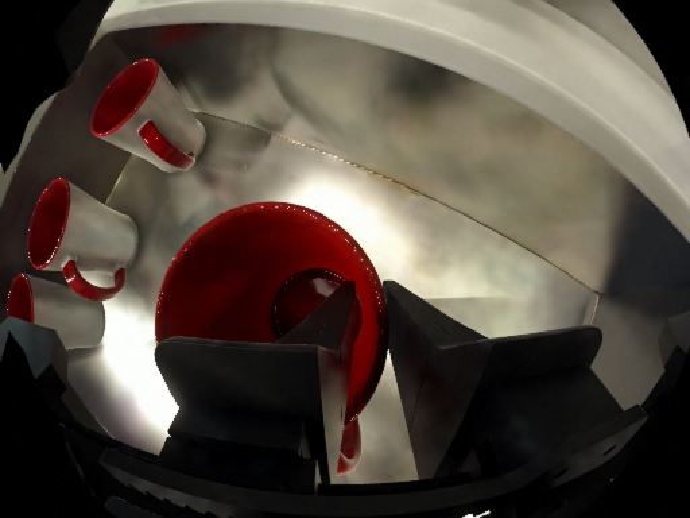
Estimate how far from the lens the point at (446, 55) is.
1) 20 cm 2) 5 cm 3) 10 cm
3)
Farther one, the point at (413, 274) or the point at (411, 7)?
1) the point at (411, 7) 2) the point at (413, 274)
2)
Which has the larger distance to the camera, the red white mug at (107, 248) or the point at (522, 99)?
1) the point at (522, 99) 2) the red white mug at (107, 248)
2)
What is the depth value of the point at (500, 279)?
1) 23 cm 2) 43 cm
1)
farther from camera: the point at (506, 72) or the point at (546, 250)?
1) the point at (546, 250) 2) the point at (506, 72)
1)
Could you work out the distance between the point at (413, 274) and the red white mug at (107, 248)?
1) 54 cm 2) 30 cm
2)
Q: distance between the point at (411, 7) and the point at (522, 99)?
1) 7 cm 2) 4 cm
1)
